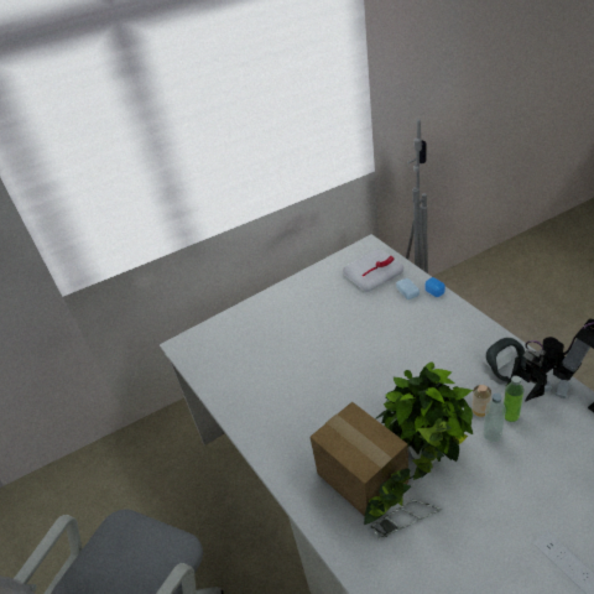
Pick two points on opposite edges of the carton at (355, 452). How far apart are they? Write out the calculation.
True span ≈ 27.6 cm
Edge pixels: (324, 425), (387, 481)
Apparent span = √((387 − 324)² + (481 − 425)²) = 84 px
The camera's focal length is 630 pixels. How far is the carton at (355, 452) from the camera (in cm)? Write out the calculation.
Depth = focal length × true span / apparent span = 630 × 27.6 / 84 = 207.0 cm
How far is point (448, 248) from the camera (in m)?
4.080
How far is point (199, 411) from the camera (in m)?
3.146
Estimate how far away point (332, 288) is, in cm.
299.6
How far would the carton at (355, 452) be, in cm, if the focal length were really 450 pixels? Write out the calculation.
Depth = focal length × true span / apparent span = 450 × 27.6 / 84 = 147.9 cm
